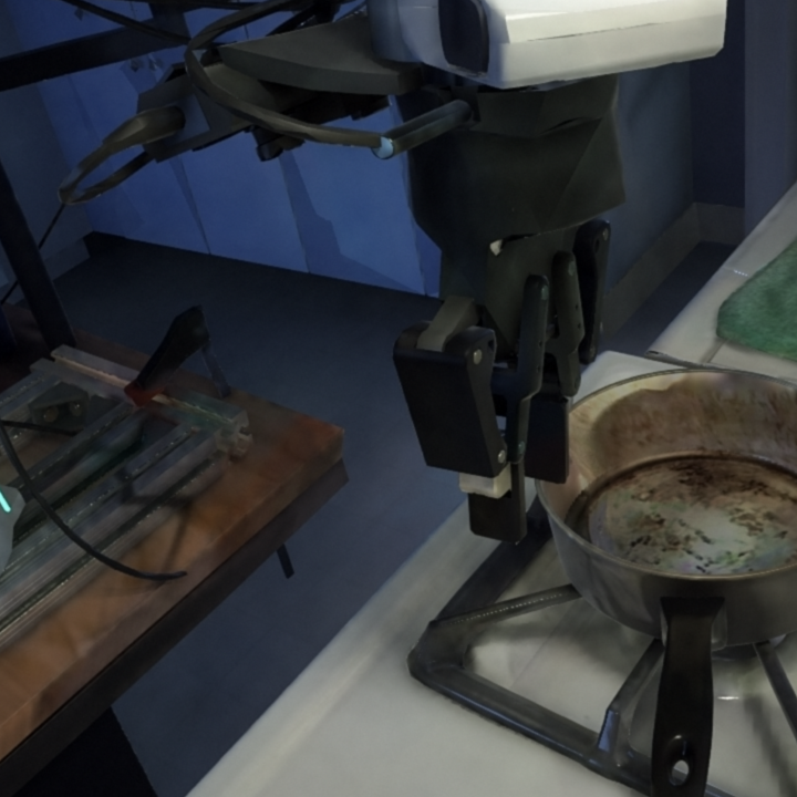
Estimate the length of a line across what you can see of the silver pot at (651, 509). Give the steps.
Real span ≈ 13.2 cm
Opposite edges: (534, 482), (780, 636)
Apparent span = √((780 - 534)² + (636 - 482)²) = 290 px
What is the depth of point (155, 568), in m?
0.742
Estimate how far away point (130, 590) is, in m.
0.728
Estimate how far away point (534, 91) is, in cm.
32.0
